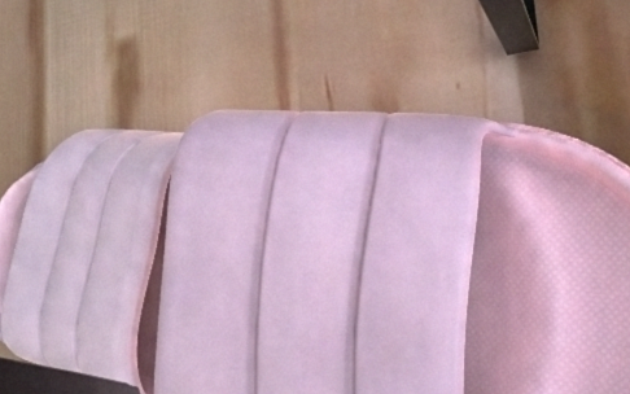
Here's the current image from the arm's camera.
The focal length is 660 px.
> Estimate, in the real 3D scene, the distance from the spot at pixel [335, 97] to the spot at pixel [473, 375]. Round it.
~12 cm
> Looking at this photo, is the spot at pixel [488, 384] or the spot at pixel [335, 97] farther from where the picture was taken?
The spot at pixel [335, 97]
> Range to the spot at pixel [488, 367]? Round it.
~17 cm
> The spot at pixel [345, 341] and the spot at pixel [160, 74]: which is further from the camera?
The spot at pixel [160, 74]
> The spot at pixel [568, 196]: less than 40 cm from camera? True or false?
True
> Please tell me the depth of the spot at pixel [473, 375] as seen from the camera. Round it.
~17 cm
